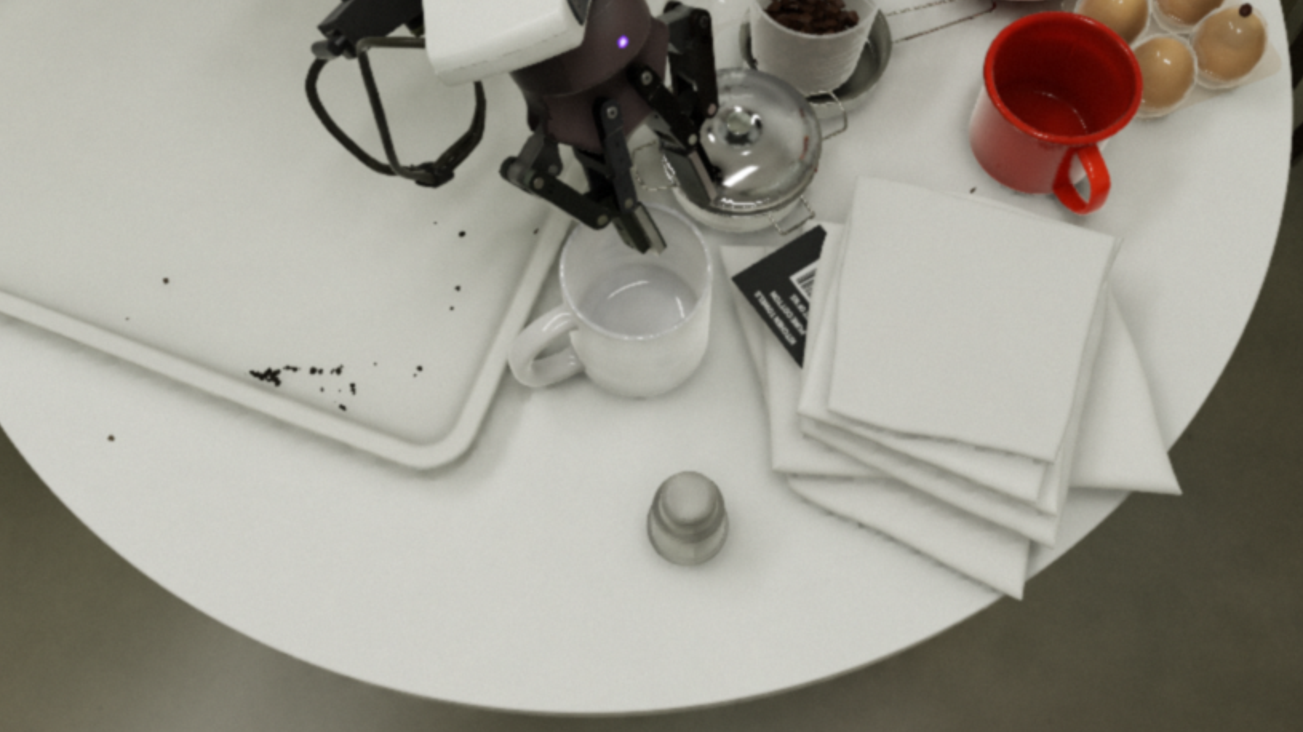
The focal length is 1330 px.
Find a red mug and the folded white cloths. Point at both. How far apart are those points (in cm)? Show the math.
Red mug: pixel (1043, 85), depth ~ 85.6 cm
Folded white cloths: pixel (1025, 290), depth ~ 72.8 cm
Gap across the image ~ 13.5 cm
Depth gap = 85.6 - 72.8 = 12.8 cm
Straight-line distance = sqrt(gap across the image**2 + depth gap**2) = sqrt(13.5**2 + 12.8**2) = 18.6 cm
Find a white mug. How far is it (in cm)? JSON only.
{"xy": [608, 296], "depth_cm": 79.4}
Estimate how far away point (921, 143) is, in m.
0.85
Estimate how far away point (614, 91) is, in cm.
64.9
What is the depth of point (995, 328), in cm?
71.5
